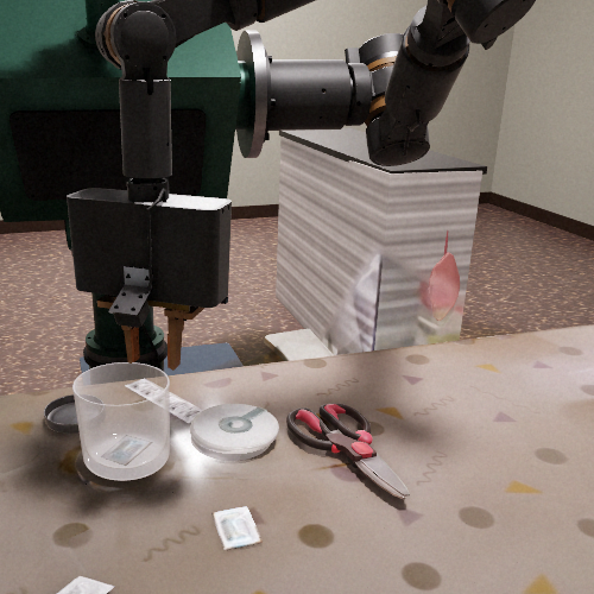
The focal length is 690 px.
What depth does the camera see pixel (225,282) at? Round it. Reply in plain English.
I'd say 61 cm.
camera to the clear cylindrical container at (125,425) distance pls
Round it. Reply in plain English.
Around 66 cm.
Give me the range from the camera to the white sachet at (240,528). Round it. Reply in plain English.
Approximately 62 cm.
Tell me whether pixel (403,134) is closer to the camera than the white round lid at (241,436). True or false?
false
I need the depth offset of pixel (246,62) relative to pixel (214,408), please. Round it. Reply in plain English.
That's about 13 cm.
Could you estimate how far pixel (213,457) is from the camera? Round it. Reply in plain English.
That's 73 cm.
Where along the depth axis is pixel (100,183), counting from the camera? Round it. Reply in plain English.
It's about 92 cm away.
